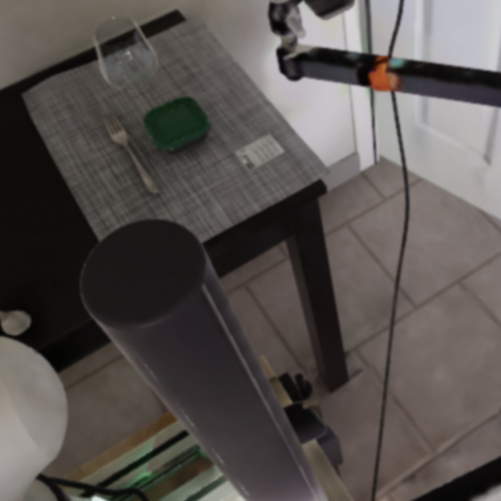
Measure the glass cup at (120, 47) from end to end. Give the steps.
Actual size ≈ 11.9 cm
Edges: (106, 18), (141, 88)
Size in pixels = √((141 − 106)² + (88 − 18)²) = 78 px
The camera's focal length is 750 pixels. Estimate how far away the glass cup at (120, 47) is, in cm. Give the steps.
Depth = focal length × actual size / size in pixels = 750 × 11.9 / 78 = 114.4 cm
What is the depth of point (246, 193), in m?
1.09
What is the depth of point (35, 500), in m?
0.61
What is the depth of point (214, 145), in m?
1.15
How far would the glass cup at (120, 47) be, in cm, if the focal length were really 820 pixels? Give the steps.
Depth = focal length × actual size / size in pixels = 820 × 11.9 / 78 = 125.1 cm
